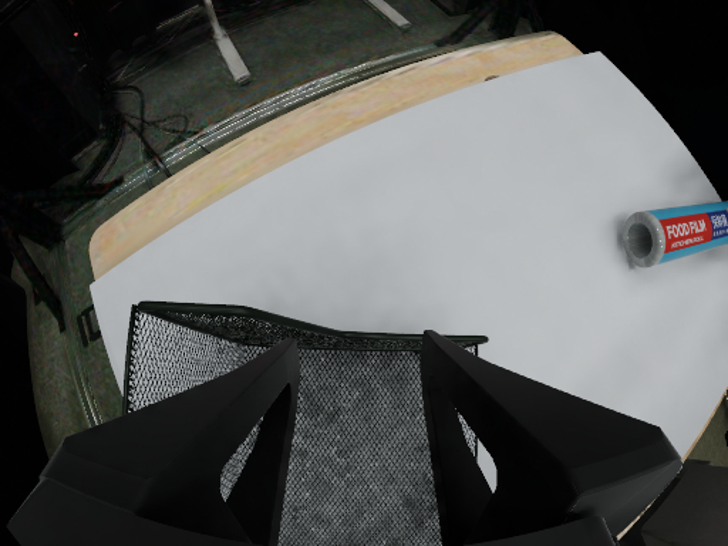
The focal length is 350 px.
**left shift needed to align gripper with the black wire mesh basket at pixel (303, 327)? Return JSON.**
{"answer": true}

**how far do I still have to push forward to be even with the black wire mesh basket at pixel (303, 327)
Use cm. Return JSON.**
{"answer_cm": 3.6}

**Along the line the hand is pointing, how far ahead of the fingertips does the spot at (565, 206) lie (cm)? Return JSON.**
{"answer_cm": 22.5}

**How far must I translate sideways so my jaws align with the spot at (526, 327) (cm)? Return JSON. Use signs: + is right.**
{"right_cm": 14.2}

